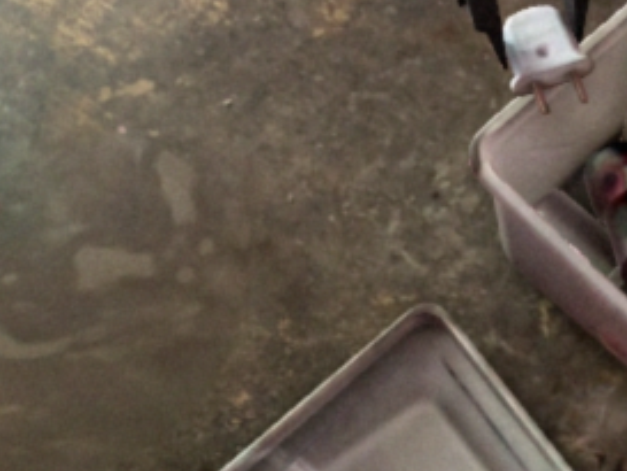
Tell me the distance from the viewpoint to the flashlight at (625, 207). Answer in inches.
31.5
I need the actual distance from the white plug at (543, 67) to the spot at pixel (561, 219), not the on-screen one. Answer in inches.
4.2
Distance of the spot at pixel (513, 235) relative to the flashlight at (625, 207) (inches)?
2.1
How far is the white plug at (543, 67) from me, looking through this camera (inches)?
29.3
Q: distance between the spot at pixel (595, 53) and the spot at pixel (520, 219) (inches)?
3.6
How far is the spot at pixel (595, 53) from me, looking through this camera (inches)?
31.2
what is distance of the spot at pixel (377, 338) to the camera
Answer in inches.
32.4
